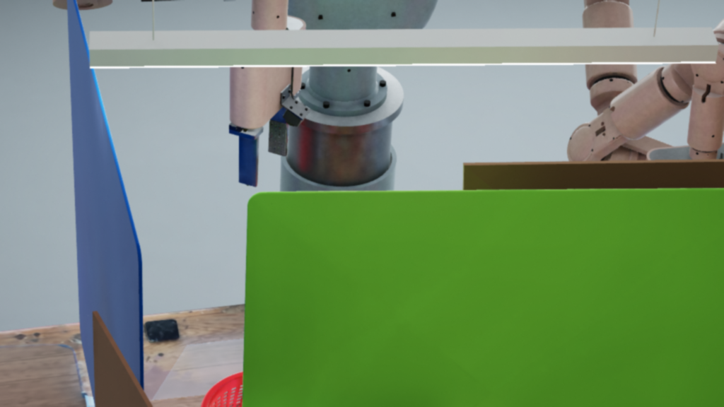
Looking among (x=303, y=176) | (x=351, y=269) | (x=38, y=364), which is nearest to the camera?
(x=351, y=269)

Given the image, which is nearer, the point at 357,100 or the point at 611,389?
the point at 611,389

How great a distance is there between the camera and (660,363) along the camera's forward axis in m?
2.734

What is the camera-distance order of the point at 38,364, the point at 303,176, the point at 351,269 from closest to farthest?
the point at 351,269, the point at 38,364, the point at 303,176

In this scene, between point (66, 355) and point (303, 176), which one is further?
point (303, 176)

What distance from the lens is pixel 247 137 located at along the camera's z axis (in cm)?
297.4

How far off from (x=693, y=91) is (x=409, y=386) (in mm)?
599

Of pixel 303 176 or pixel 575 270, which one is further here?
pixel 303 176

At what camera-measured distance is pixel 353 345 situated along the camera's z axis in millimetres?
2682

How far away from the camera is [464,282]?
2.640 m

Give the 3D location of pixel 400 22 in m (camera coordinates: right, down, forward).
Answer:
(0.055, -0.258, 3.277)

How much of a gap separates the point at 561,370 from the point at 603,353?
0.176 ft

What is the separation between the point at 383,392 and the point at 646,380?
31.5cm

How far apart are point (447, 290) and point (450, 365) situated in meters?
0.113

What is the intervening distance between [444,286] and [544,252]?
122mm

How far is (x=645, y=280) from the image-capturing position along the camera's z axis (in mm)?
2658

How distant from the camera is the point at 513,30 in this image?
2692 millimetres

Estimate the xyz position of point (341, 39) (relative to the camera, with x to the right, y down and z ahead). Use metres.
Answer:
(-0.024, -0.189, 2.657)

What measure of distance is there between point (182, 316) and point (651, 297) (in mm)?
882

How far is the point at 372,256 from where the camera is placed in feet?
8.555

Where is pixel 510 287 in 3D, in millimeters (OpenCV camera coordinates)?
(171, 97, 2650)

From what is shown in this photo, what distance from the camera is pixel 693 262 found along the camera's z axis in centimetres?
264.9

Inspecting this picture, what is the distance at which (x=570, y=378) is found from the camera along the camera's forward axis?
273.7cm
